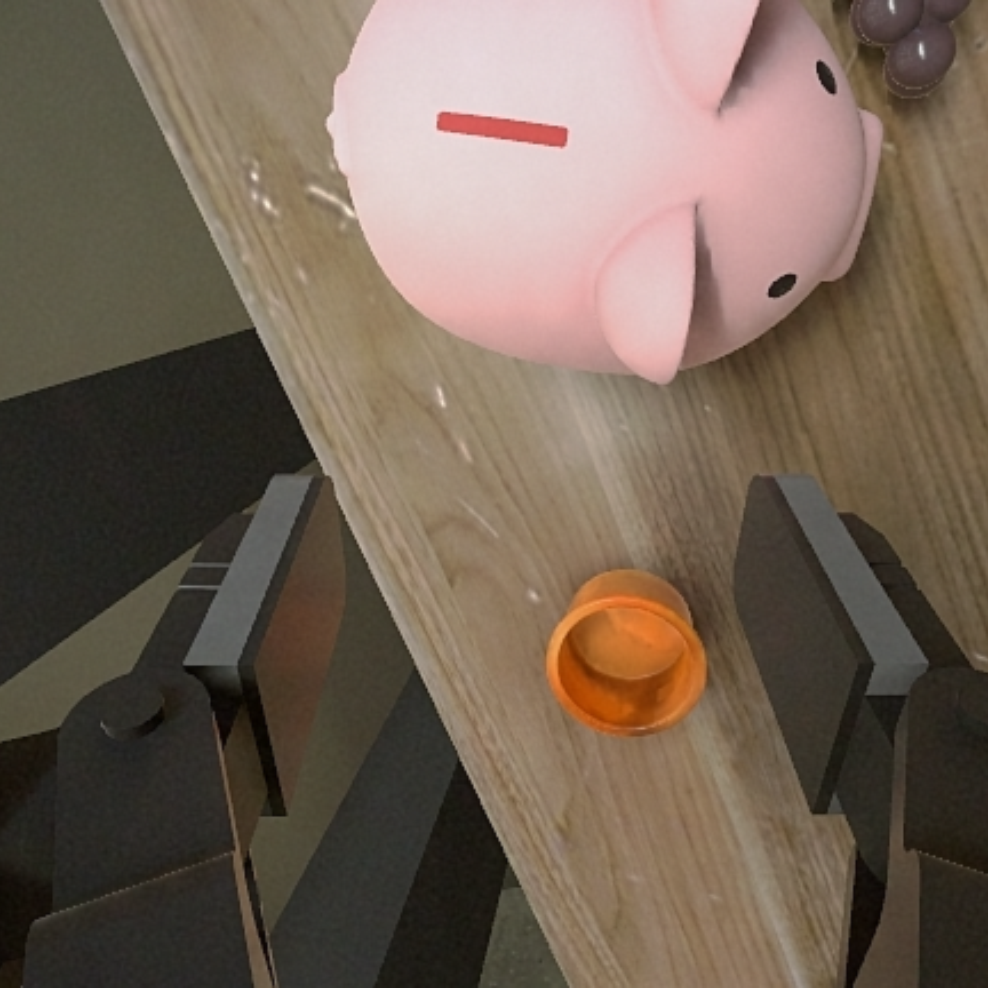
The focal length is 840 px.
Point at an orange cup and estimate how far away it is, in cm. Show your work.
Pixel: (643, 641)
Endpoints: (626, 570), (626, 735)
Span in the image = 735 − 570 = 165 px
Actual span ≈ 6.4 cm
Distance from the camera = focal length × actual span / span in the image = 840 × 6.4 / 165 = 32.6 cm
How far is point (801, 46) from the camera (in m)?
0.190
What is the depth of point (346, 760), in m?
1.492
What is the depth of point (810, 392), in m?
0.307
